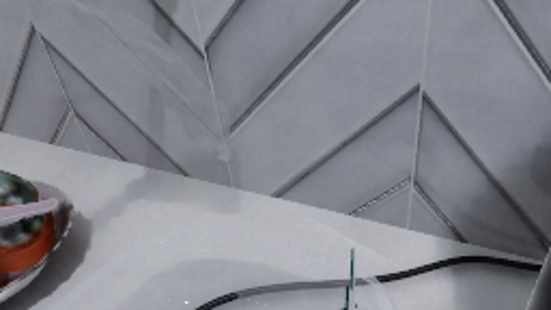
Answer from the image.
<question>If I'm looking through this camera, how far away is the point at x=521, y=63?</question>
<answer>22.9 centimeters</answer>
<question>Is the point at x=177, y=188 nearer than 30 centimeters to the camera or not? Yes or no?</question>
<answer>No</answer>
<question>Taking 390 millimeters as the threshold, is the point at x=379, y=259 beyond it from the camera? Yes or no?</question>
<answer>No</answer>
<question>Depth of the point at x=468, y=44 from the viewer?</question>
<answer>23.9 centimeters</answer>
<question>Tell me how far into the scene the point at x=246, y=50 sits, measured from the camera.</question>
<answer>31.5 centimeters</answer>
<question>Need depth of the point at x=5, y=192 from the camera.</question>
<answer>35.3 centimeters</answer>
